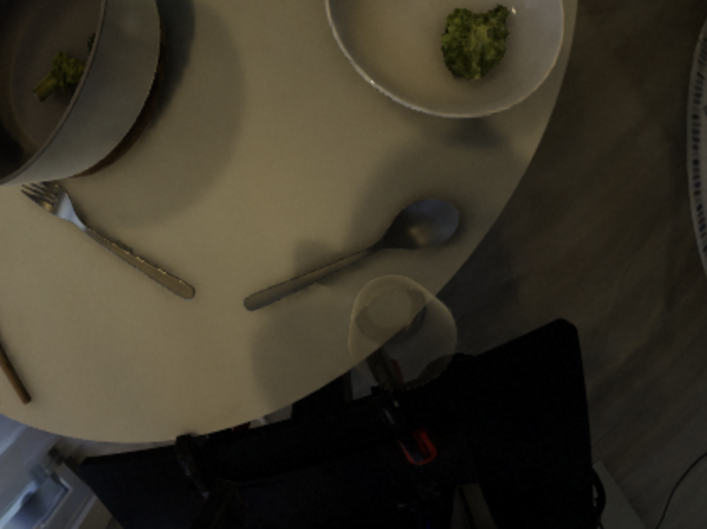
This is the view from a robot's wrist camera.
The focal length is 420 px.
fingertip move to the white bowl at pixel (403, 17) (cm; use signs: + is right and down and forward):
3, -24, 19
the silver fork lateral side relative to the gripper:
left
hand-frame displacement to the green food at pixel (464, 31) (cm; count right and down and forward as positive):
8, -22, 17
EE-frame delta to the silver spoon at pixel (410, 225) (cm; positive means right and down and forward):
4, -8, 22
